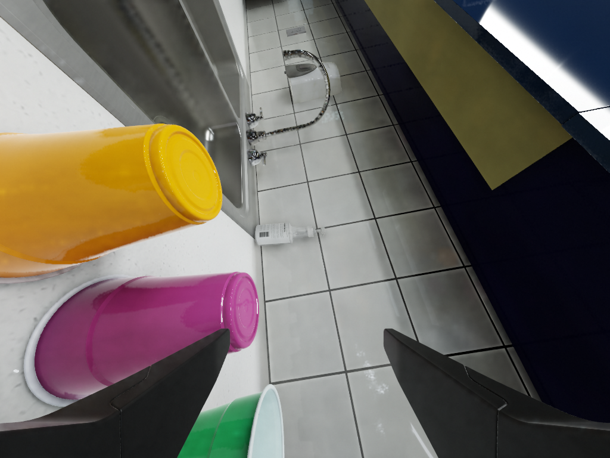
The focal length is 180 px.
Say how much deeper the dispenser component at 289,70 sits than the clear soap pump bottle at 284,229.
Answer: 9.2 in
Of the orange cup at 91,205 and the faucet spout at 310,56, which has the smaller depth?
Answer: The orange cup
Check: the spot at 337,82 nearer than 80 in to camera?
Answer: Yes
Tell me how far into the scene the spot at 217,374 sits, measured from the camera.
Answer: 3.1 in
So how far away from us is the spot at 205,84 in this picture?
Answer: 20.0 in
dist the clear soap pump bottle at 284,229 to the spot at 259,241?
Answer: 3.3 in
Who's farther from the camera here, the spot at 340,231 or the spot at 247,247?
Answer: The spot at 340,231
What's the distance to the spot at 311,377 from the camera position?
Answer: 18.3 in
